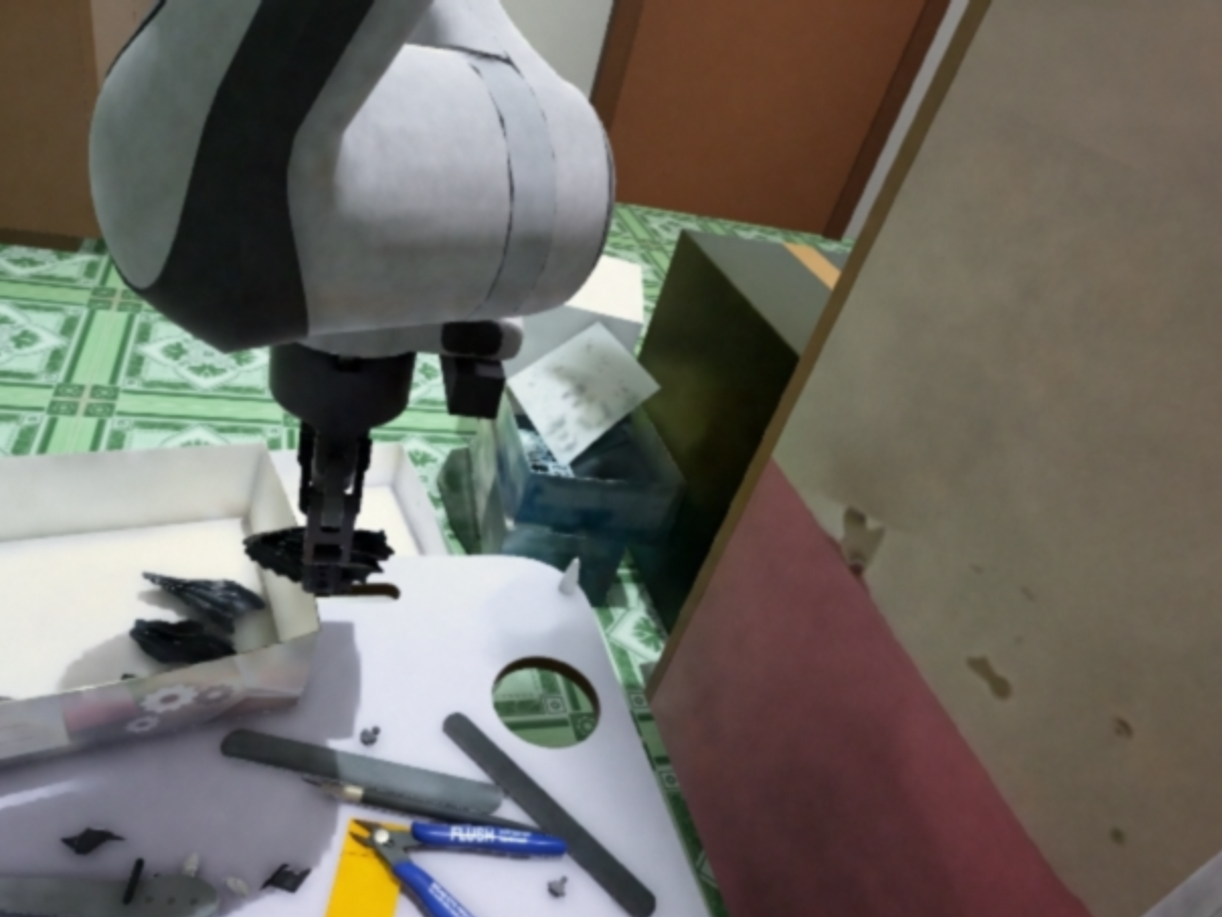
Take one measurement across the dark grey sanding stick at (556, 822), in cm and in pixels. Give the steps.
True span ≈ 17.7 cm
Edges: (446, 718), (651, 913)
Span in the image = √((651 − 446)² + (913 − 718)²) = 283 px
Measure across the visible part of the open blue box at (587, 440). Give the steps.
True span ≈ 20.6 cm
Edges: (502, 456), (655, 429)
Span in the image = √((655 − 502)² + (456 − 429)²) = 155 px
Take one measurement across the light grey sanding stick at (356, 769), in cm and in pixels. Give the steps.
True span ≈ 17.8 cm
Edges: (222, 740), (501, 802)
Span in the image = √((501 − 222)² + (802 − 740)²) = 286 px
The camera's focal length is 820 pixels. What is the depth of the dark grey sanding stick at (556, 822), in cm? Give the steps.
Depth = focal length × true span ÷ span in the image = 820 × 17.7 ÷ 283 = 51.3 cm
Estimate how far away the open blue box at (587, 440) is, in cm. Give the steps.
Depth = focal length × true span ÷ span in the image = 820 × 20.6 ÷ 155 = 109.0 cm
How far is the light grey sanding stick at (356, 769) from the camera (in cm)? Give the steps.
Depth = focal length × true span ÷ span in the image = 820 × 17.8 ÷ 286 = 51.0 cm
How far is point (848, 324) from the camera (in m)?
0.648
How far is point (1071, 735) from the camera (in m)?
0.457
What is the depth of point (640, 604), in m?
1.094
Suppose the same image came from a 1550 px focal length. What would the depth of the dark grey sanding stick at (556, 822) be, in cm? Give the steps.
Depth = focal length × true span ÷ span in the image = 1550 × 17.7 ÷ 283 = 96.9 cm
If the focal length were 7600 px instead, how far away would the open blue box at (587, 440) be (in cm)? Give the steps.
Depth = focal length × true span ÷ span in the image = 7600 × 20.6 ÷ 155 = 1010.1 cm
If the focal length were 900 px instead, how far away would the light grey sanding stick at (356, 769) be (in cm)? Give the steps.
Depth = focal length × true span ÷ span in the image = 900 × 17.8 ÷ 286 = 56.0 cm
